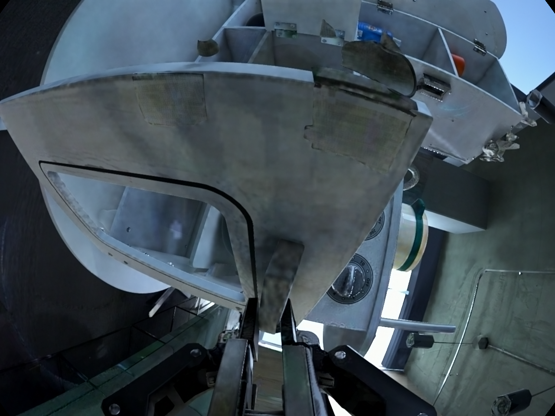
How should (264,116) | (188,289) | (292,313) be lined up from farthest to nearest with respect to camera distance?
(188,289) > (292,313) > (264,116)

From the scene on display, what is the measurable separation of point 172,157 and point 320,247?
0.067 m

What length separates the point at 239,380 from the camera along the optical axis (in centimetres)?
6.9

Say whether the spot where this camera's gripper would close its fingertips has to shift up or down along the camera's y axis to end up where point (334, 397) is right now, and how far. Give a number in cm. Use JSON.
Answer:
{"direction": "down", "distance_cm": 2.6}

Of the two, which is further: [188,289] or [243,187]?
[188,289]

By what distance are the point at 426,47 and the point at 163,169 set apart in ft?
2.588

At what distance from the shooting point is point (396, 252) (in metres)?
0.329

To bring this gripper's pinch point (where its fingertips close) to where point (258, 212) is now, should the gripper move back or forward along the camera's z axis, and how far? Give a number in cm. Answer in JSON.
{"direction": "back", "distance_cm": 5.3}

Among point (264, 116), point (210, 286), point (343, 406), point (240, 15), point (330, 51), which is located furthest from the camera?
point (240, 15)

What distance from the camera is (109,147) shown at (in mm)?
81

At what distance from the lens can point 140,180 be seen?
0.093m

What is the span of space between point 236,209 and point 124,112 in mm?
56

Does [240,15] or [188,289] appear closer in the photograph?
[188,289]

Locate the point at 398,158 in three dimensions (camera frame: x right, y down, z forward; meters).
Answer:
(0.031, -0.013, 0.053)

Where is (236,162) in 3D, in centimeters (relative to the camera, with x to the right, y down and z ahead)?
(-1.2, -1.4, 7.0)

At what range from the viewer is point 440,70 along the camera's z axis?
345 mm

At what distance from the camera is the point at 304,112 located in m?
0.052

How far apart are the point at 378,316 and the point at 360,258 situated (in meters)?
0.072

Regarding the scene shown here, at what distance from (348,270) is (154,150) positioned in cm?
22.3

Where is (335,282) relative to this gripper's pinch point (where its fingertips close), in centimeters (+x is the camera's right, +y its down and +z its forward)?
(6.7, 1.5, 9.7)

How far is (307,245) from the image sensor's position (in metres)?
0.096

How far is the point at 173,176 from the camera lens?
84mm

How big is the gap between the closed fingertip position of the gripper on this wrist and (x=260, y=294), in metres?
0.029

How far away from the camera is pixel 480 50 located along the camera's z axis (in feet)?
1.264

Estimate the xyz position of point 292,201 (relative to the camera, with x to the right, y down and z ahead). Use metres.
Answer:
(0.005, -0.002, 0.077)

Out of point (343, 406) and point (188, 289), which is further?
point (188, 289)

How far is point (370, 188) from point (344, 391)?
0.100 m
